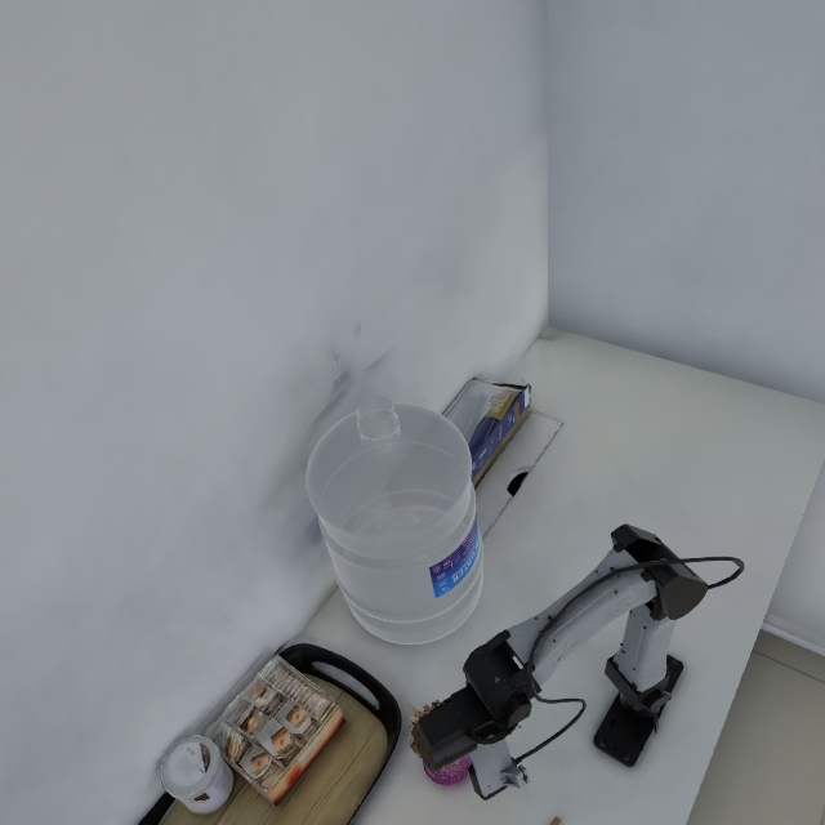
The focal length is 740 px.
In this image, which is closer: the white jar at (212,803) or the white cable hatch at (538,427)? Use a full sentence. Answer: When the white jar at (212,803) and the white cable hatch at (538,427) are compared by distance to the camera, the closer is the white jar.
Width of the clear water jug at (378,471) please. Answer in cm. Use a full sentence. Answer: The real width of the clear water jug at (378,471) is about 25.4 cm.
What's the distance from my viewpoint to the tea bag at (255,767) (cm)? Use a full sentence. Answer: The camera is separated from the tea bag at (255,767) by 113.4 cm.
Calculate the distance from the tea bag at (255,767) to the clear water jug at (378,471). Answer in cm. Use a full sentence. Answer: The distance from the tea bag at (255,767) to the clear water jug at (378,471) is 50.1 cm.
